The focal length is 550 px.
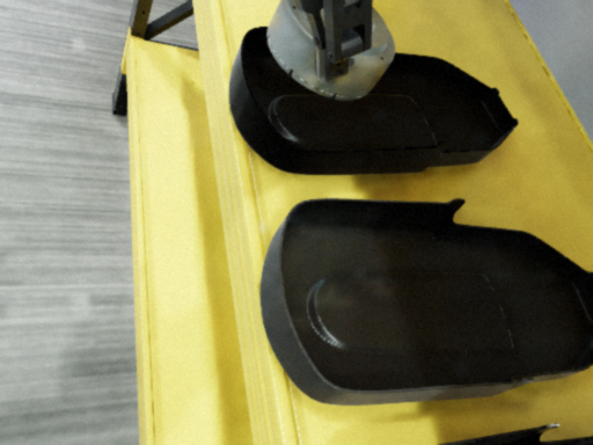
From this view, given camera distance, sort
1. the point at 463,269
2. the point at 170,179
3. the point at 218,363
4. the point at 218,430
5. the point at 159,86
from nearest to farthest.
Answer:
the point at 463,269 → the point at 218,430 → the point at 218,363 → the point at 170,179 → the point at 159,86

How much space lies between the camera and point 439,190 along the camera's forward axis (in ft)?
1.702

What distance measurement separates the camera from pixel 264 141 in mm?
418

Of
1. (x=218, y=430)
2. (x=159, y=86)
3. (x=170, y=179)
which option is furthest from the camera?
(x=159, y=86)

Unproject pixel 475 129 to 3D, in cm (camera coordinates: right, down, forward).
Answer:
(19.2, -10.0, 58.6)

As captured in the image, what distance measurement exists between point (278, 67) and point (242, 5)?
0.101m

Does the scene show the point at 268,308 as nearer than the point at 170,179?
Yes

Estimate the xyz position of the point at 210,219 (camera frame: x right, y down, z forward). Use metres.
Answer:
(-0.142, -0.005, 0.900)

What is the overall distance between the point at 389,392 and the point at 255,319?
107 millimetres

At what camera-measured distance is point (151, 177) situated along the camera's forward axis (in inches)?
35.33

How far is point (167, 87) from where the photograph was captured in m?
1.022

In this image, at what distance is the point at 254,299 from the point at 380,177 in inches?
7.12

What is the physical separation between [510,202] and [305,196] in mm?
238

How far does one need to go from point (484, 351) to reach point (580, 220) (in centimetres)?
25.4

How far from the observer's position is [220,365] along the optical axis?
0.773 meters

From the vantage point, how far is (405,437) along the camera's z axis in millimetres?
364

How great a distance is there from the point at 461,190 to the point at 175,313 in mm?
452

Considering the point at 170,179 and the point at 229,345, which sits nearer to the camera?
the point at 229,345

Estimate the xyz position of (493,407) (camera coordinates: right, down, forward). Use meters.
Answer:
(0.147, 0.138, 0.407)

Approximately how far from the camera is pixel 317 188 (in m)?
0.455

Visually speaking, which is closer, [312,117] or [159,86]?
[312,117]

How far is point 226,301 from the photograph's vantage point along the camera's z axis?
0.831m

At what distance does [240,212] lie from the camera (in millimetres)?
418
